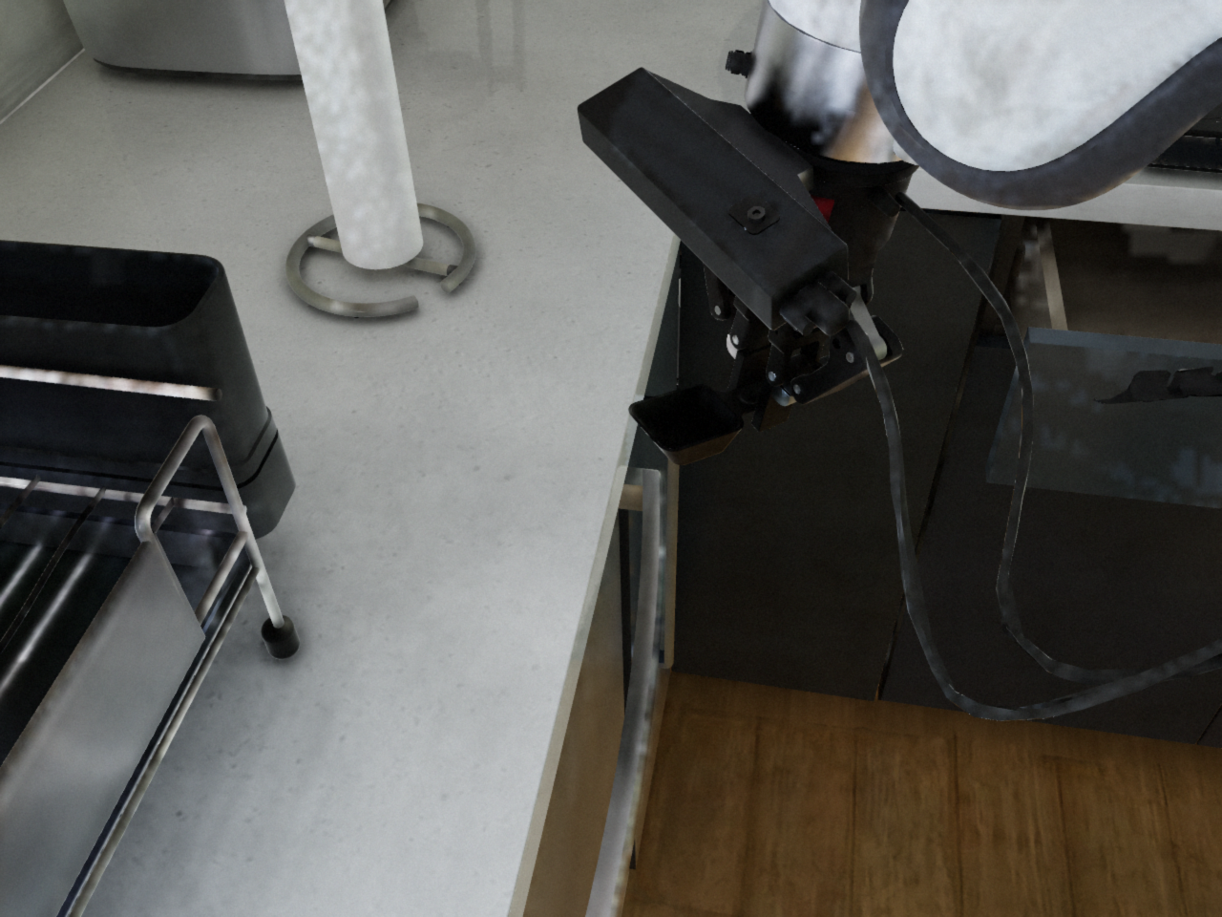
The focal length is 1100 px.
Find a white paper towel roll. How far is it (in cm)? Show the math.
Location: (367, 234)
Opposite edges: (316, 139), (402, 119)
Size in pixels = √((402 − 316)² + (139 − 119)²) = 88 px
Physical size ≈ 6.0 cm
Depth = focal length × physical size ÷ size in pixels = 1100 × 6.0 ÷ 88 = 75.0 cm
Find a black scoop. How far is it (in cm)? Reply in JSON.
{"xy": [695, 432], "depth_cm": 60.0}
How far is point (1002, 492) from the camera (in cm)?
117.4
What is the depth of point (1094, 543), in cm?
120.2
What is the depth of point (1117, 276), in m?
1.054
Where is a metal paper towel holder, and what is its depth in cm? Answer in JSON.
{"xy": [381, 309], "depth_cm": 77.5}
